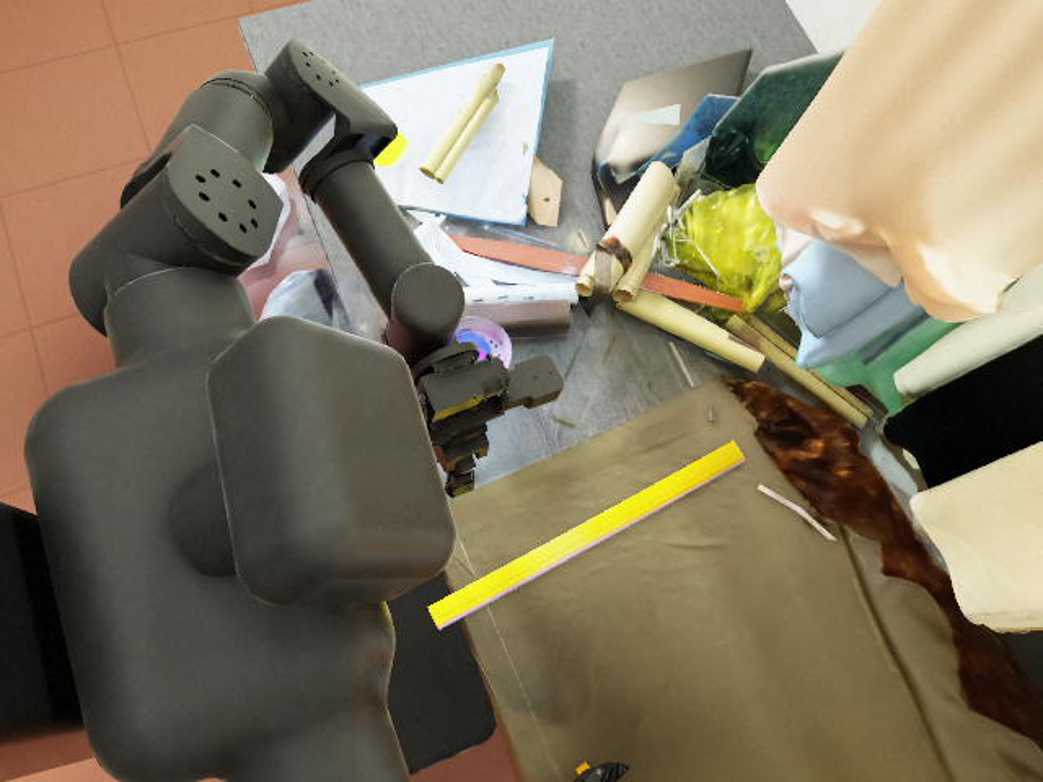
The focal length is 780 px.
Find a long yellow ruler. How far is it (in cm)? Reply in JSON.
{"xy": [536, 567], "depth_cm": 110.0}
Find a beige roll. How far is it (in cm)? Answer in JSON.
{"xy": [631, 243], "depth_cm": 119.7}
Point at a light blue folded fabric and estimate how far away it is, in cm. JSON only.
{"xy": [843, 287], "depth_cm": 92.0}
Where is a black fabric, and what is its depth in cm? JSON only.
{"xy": [944, 442], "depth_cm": 91.9}
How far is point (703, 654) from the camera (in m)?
1.09
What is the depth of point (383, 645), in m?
0.47
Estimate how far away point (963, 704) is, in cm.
109.1
